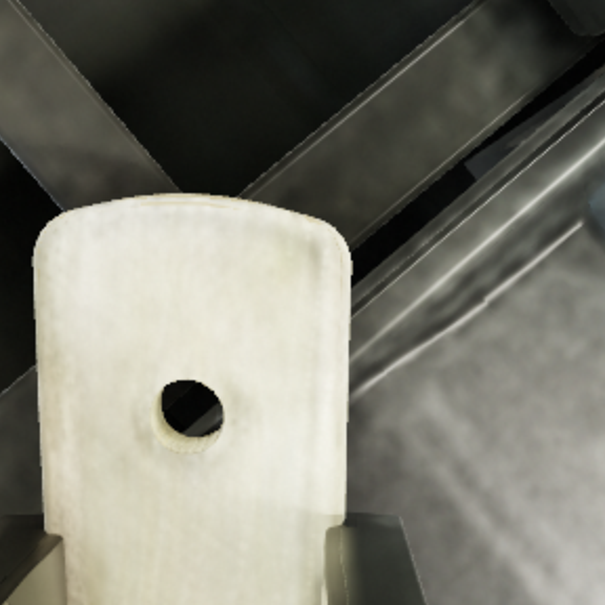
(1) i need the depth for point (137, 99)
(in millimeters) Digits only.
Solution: 163
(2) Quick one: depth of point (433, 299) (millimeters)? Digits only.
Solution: 119
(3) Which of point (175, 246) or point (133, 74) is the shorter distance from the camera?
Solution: point (175, 246)
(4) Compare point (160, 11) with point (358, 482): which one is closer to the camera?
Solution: point (358, 482)
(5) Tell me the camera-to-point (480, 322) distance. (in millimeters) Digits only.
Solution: 125
